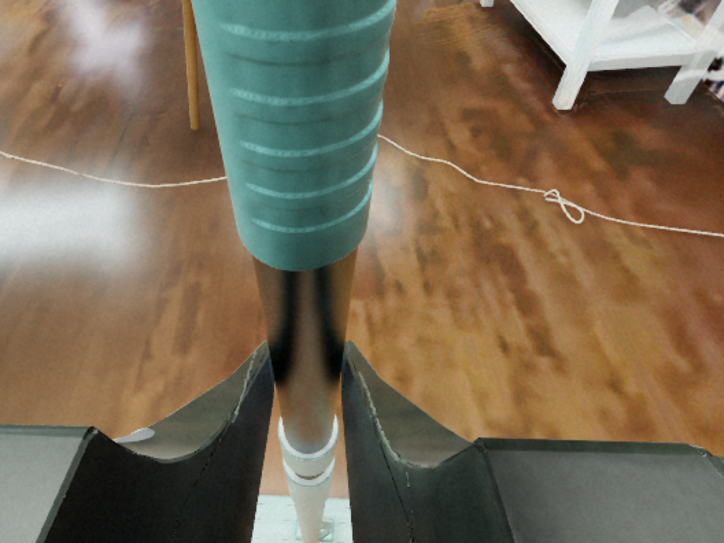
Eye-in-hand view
distance between the mop seen at (318,11) and the surface at (157,244) - 1.382 m
nearer item, the mop seen at (318,11) vs the surface at (161,377) - the mop seen at (318,11)
measured depth of the surface at (157,244) - 1.285 m
depth reading for the surface at (52,128) - 1.599 m
the surface at (224,325) distance from lens - 1.140 m
the surface at (28,409) depth (from camera) - 0.989 m
